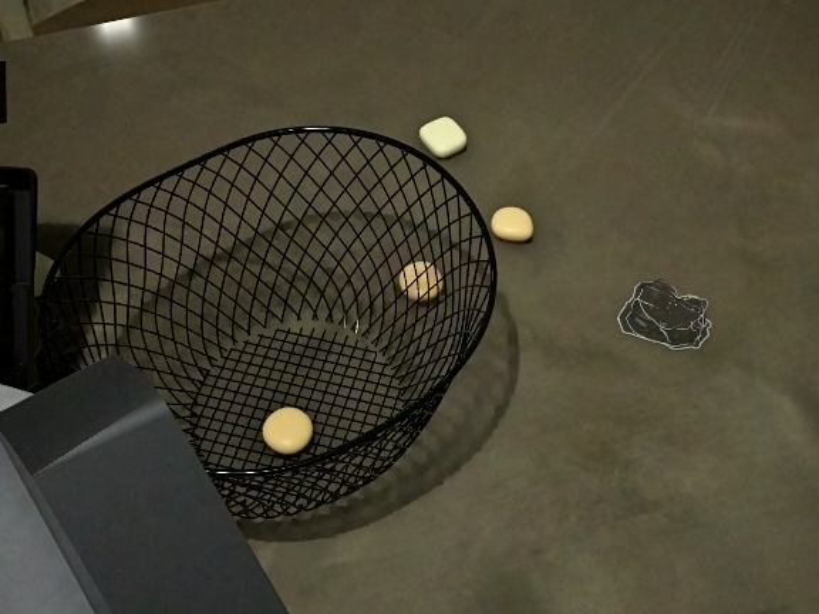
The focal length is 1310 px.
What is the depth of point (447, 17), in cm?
84.8
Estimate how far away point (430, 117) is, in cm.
79.2
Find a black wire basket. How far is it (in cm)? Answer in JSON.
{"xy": [397, 418], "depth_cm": 53.6}
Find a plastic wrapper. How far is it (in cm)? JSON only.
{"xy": [664, 321], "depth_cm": 69.6}
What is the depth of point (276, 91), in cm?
79.4
